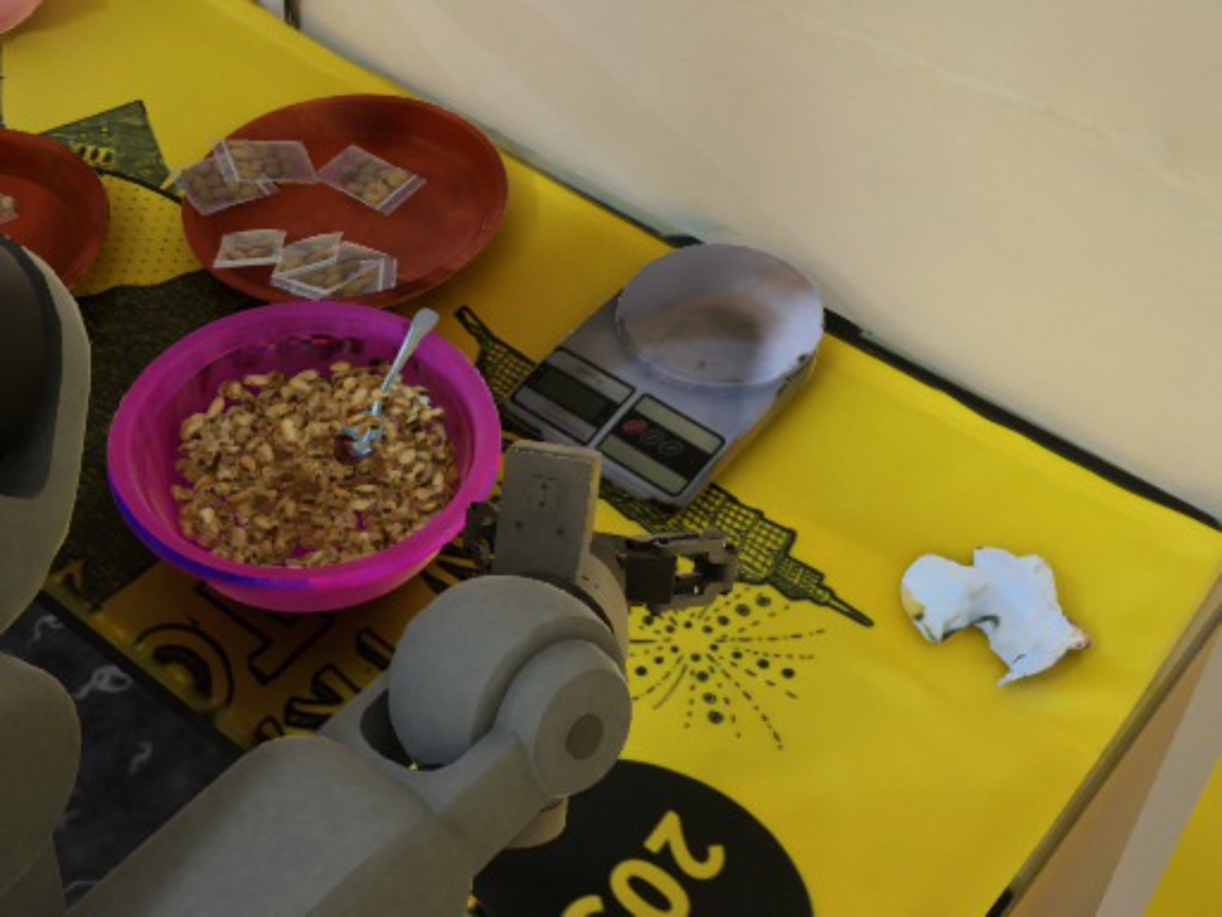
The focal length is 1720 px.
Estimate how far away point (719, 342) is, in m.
1.223
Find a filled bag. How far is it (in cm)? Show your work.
Pixel: (247, 156)
Edges: (214, 159), (310, 162)
Apparent size = √((310 - 214)² + (162 - 159)²) = 96 px
Real size ≈ 7.6 cm
Distance from the camera = focal length × real size / apparent size = 1720 × 7.6 / 96 = 136.2 cm
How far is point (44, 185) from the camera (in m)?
1.387
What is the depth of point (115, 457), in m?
1.082
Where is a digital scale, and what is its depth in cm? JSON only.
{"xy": [705, 318], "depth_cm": 124.0}
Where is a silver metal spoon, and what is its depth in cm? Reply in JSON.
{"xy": [347, 440], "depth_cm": 114.1}
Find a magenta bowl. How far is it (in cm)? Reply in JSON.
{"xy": [258, 347], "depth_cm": 118.0}
